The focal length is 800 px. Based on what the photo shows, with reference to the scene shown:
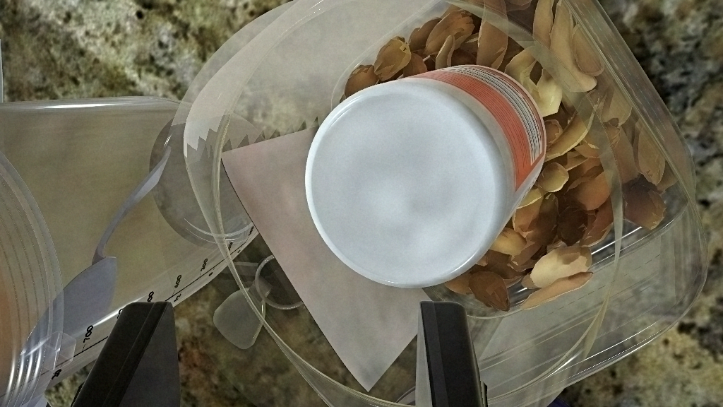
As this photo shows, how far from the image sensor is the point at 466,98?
0.19m

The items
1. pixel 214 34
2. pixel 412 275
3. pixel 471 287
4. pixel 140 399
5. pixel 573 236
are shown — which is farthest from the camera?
pixel 214 34

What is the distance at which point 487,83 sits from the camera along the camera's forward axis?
0.22 meters

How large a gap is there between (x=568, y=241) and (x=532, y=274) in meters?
0.02

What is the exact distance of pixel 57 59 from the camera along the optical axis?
40.4 cm

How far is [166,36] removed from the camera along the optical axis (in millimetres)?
378

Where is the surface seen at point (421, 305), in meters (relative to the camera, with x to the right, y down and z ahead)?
(0.009, 0.016, 0.125)

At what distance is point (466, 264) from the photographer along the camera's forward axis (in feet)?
0.61

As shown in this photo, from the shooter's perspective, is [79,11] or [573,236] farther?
[79,11]

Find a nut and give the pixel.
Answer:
(553, 177)

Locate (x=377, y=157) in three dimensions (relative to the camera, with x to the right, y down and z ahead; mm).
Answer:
(4, -11, 191)

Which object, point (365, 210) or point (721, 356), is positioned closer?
point (365, 210)

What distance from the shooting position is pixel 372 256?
196mm

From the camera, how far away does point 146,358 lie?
0.371ft

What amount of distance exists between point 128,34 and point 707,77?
10.25 inches

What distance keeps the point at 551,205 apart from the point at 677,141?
0.05 metres

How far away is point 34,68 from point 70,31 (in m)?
0.03

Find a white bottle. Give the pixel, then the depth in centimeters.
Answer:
[408,145], 18.8 centimeters

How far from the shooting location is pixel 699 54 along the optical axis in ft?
0.98
